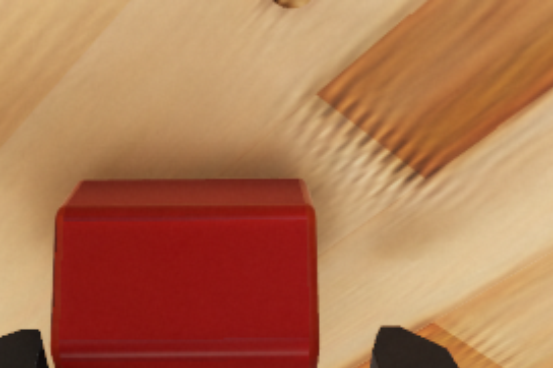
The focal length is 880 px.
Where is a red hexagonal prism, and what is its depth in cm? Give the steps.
Location: (194, 350)
Opposite edges: (51, 302), (319, 302)
Size in the image = 319 - 51 = 268 px
Actual size ≈ 4.0 cm
Distance from the camera = focal length * actual size / size in the image = 880 * 4.0 / 268 = 13.1 cm
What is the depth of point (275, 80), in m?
0.140
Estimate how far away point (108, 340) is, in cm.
13.1
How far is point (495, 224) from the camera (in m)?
0.165
